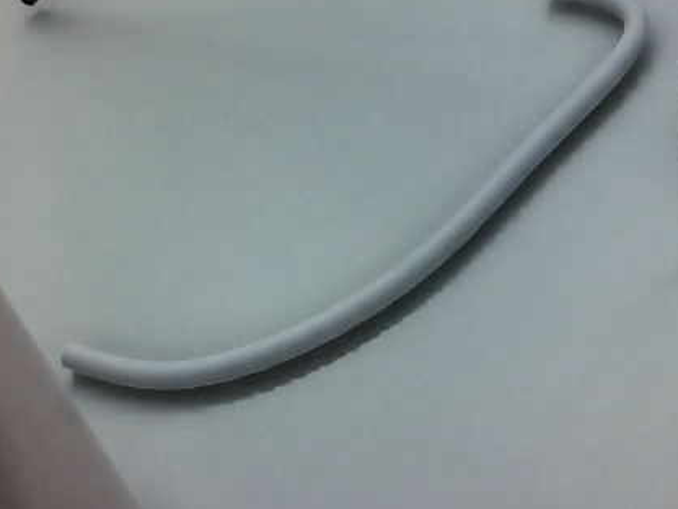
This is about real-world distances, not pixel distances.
| measured distance pixel (325, 380) to pixel (116, 185) | 9.6 centimetres |
| pixel (325, 380) depth value | 30.2 centimetres |
| farther one between pixel (537, 20) and pixel (471, 486) | pixel (537, 20) |
| camera-to-pixel (321, 493) distance | 28.4 centimetres |
| pixel (519, 310) depth estimate | 30.6 centimetres |
| camera depth of pixel (116, 185) | 35.3 centimetres |
| lens-to-pixel (677, 439) distance | 27.9 centimetres |
